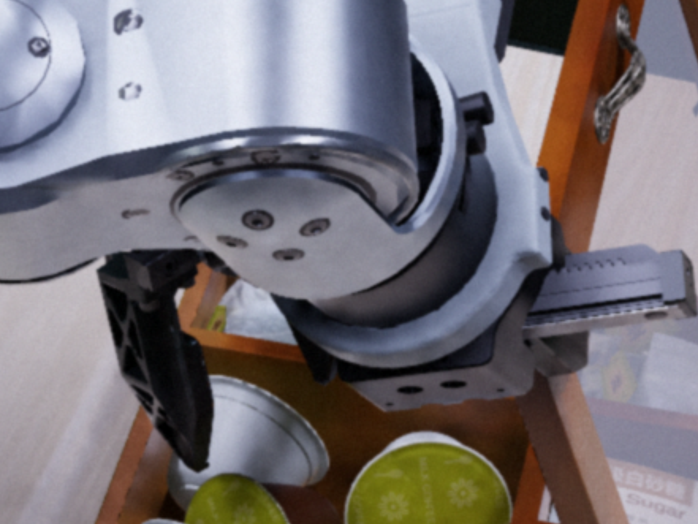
Which one is less deep in the scene, the point at (554, 84) or the white capsule near (445, 508)?

white capsule near (445, 508)

Which one is less deep in the scene, the point at (178, 333) or the point at (40, 208)?

point at (40, 208)

Which one is less deep in the scene, the point at (375, 277) or the point at (516, 482)?

point at (375, 277)

Which one is less deep in the scene, the point at (410, 412) or the point at (502, 271)?

point at (502, 271)

Estimate the distance that separates the point at (516, 482) and the white capsule near (445, 508). Report lengths in centimetres. Number only.

4.7

